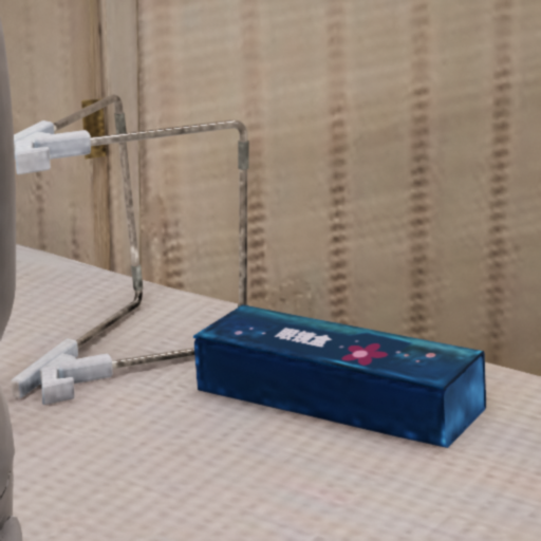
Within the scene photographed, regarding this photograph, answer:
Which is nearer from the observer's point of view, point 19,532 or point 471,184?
point 19,532

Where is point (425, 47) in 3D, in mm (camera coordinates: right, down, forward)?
(110, -159, 1077)

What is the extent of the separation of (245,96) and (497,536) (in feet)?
1.534

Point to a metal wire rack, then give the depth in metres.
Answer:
(32,148), 0.869 metres

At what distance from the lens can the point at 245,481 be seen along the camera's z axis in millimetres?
819

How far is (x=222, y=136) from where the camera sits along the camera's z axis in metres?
1.137

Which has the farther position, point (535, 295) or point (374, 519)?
point (535, 295)

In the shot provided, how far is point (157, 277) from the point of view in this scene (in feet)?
3.904

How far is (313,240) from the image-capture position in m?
1.149

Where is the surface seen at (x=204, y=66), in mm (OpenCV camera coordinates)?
(-49, -151, 1122)

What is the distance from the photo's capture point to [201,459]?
2.772ft

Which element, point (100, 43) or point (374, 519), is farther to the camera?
point (100, 43)

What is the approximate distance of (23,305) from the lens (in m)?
1.073

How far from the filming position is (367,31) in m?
1.083

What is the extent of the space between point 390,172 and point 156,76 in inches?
7.43

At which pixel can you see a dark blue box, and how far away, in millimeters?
[291, 347], 895 millimeters

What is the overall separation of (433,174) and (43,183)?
341 millimetres

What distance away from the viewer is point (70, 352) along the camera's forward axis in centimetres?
97.1

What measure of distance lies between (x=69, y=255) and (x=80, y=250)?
0.81 inches
